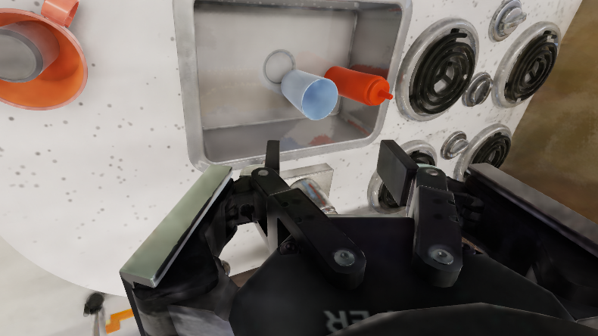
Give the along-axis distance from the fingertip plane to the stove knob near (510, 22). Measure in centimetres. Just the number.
24.6
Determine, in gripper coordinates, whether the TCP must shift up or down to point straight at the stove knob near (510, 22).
up
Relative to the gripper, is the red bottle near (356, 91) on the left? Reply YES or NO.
NO.
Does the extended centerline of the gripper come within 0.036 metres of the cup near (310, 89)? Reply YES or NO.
YES.
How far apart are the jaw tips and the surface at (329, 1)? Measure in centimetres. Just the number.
18.0
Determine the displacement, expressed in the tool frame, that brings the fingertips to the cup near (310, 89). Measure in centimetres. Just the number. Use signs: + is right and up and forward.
(1.1, -1.5, 21.0)
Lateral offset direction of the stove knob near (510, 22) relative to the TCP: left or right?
right
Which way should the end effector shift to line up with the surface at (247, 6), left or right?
left
